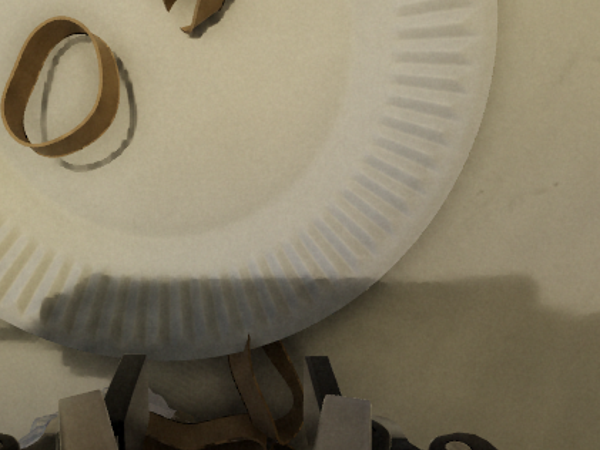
To face the spot at pixel [61, 191] head-on, the hand should translate 6.2 centimeters left and 4.7 centimeters up.
The side offset from the fingertips to the spot at pixel [30, 63] works out to 6.6 centimeters left.
From where the picture was taken, the spot at pixel [61, 191] is about 22.5 centimeters away.
In the gripper's camera frame, the direction toward the spot at pixel [30, 63] is up.
Only counting the approach direction, the spot at pixel [30, 63] is forward of the fingertip plane by 4.5 centimeters.
